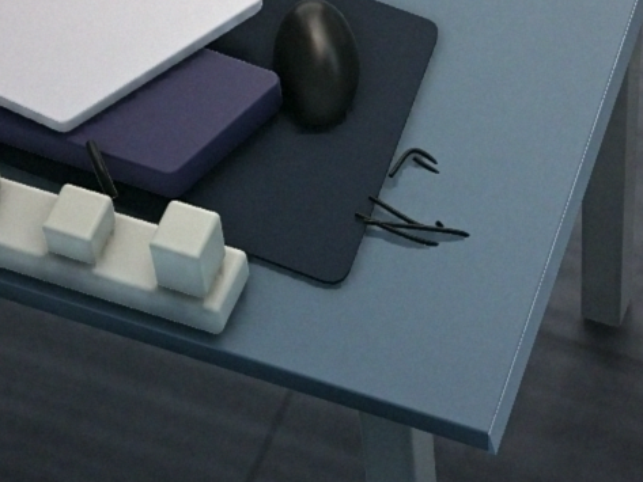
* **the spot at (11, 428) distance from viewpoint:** 2.73 m.
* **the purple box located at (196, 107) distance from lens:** 1.98 m.
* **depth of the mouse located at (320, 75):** 1.99 m.
